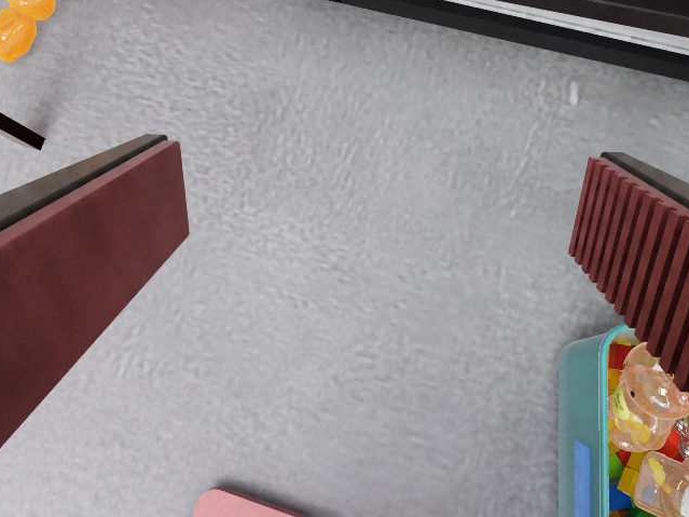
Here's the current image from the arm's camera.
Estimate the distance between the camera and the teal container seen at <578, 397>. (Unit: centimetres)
The depth of the teal container seen at <578, 397> is 66.9 centimetres.
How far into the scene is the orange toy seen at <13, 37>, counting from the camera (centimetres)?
From where the picture was taken, the orange toy seen at <13, 37> is about 94.9 centimetres away.
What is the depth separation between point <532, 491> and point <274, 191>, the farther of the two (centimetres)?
The camera's distance to point <274, 191> is greater than its distance to point <532, 491> by 12.6 centimetres.
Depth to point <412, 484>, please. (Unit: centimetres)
The z-distance from the camera to point <412, 484> is 79.5 centimetres.
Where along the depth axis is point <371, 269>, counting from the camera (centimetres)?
The image puts point <371, 269> at a depth of 85.7 centimetres.
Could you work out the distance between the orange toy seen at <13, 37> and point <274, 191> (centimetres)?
Taking depth into account, the orange toy seen at <13, 37> and point <274, 191> are 55.1 centimetres apart.
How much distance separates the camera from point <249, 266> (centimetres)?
The depth of point <249, 266> is 88.2 centimetres.
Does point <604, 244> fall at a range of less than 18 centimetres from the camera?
yes
